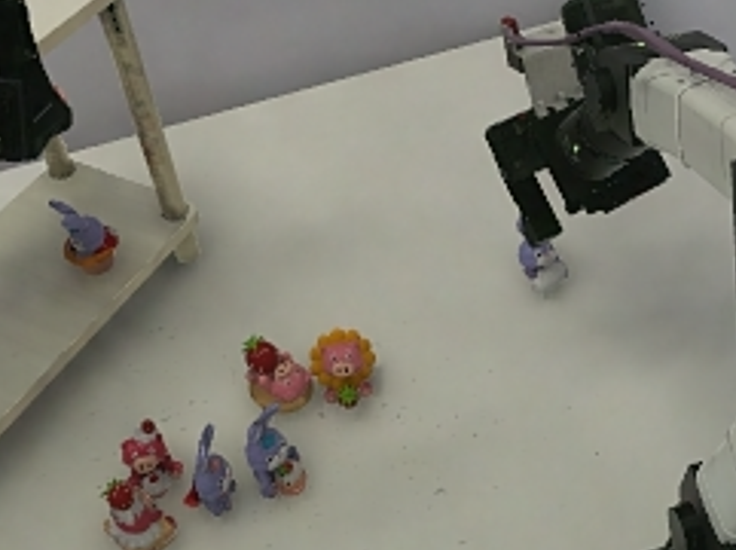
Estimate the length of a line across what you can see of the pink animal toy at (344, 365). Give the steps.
True size ≈ 5.9 cm
Endpoints: (330, 336), (360, 396)
Apparent size = √((360 - 330)² + (396 - 336)²) = 67 px
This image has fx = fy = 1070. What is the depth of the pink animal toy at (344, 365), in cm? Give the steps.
Distance from the camera = focal length · true size / apparent size = 1070 · 5.9 / 67 = 94.2 cm
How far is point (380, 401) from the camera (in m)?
0.967
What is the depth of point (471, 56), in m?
1.360
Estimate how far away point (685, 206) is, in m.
1.110
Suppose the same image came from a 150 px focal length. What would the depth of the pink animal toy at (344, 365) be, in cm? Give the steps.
Distance from the camera = focal length · true size / apparent size = 150 · 5.9 / 67 = 13.2 cm
